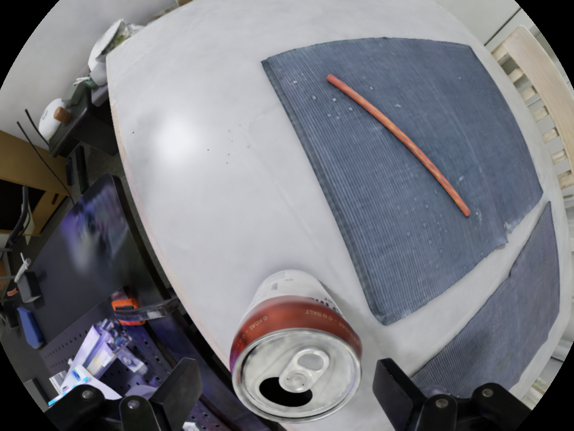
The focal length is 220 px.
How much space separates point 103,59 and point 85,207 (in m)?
0.778

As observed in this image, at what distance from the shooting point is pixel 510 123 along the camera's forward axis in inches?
8.33

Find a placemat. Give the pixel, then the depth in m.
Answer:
[496,339], 0.179 m

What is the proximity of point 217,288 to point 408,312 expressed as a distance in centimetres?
19.6

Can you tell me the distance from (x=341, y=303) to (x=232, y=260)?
0.364 ft

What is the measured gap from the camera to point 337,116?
20.5 cm

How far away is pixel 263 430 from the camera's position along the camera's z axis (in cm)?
19.3

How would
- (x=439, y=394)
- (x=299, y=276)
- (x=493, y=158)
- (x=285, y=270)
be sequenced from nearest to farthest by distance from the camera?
(x=439, y=394)
(x=299, y=276)
(x=285, y=270)
(x=493, y=158)

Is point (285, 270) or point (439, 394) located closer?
point (439, 394)

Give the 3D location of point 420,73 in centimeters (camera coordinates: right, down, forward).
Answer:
(18.6, -19.7, 21.4)

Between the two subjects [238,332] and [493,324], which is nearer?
[238,332]

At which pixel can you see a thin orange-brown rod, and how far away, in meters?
(371, 108), 0.198 meters

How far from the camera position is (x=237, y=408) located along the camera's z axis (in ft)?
0.647

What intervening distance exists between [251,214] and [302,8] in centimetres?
33.1

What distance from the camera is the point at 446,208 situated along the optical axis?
0.646ft

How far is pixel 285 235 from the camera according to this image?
19.7 centimetres

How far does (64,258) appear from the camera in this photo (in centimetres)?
21.3

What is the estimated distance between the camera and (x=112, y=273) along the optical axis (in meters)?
0.212

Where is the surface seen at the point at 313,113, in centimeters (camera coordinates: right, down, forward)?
(2.7, -10.5, 20.5)
